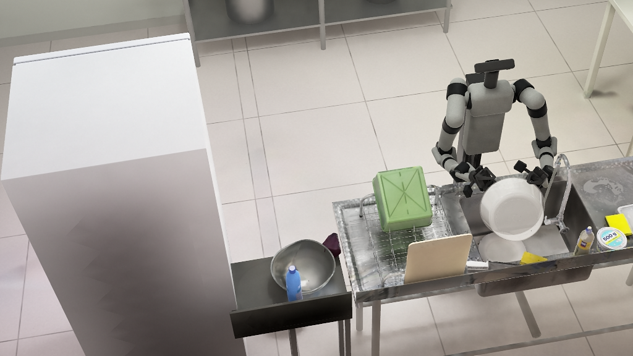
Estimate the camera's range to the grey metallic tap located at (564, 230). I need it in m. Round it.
Approx. 3.1 meters
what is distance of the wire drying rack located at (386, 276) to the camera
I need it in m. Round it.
Approx. 3.2 meters
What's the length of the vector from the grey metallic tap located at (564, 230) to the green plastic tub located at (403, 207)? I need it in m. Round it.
Approx. 0.7 meters
